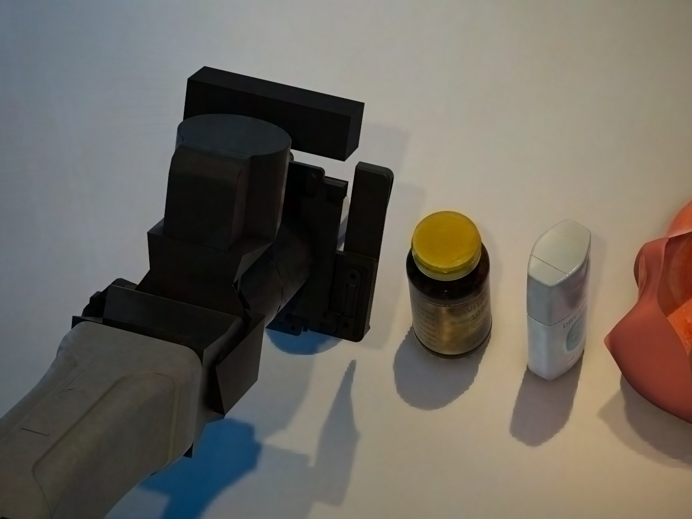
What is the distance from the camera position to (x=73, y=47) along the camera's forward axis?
142.7 cm

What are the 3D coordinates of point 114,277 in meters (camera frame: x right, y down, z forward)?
(-0.149, 0.012, 1.330)

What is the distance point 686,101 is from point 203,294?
0.473 m

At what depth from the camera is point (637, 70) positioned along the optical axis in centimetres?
137.9

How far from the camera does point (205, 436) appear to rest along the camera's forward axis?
1266 millimetres

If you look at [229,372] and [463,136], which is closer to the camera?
[229,372]

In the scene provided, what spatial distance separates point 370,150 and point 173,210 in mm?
379

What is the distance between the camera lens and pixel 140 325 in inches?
38.00

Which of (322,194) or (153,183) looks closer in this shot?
(322,194)

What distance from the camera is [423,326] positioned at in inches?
49.33

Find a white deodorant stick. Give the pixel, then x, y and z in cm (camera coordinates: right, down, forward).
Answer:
(568, 334), at (13.2, 4.5, 122.6)

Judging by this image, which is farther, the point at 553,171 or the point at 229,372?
the point at 553,171

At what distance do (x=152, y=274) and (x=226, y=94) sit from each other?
0.375 feet

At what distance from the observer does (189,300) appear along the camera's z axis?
1.015 metres

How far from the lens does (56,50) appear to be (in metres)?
1.427

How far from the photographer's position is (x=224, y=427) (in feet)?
4.161

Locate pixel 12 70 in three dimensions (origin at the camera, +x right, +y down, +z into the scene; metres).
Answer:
(-0.230, -0.130, 1.421)

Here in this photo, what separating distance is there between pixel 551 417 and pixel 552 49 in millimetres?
276
